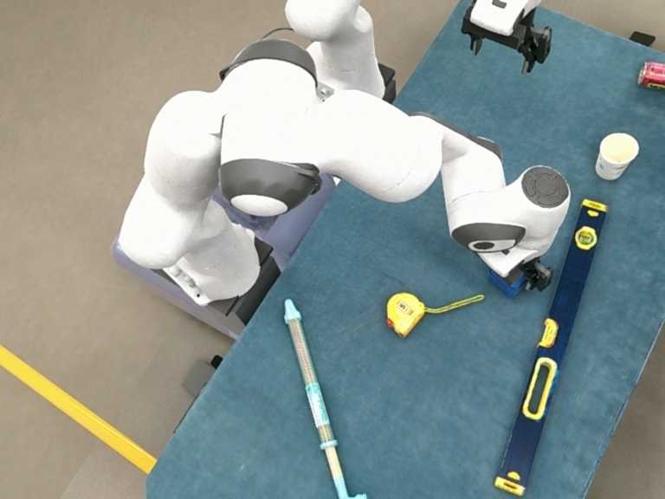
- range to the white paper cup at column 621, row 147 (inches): 54.0
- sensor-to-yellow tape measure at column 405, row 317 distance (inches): 50.9
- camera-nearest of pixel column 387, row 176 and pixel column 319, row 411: pixel column 387, row 176
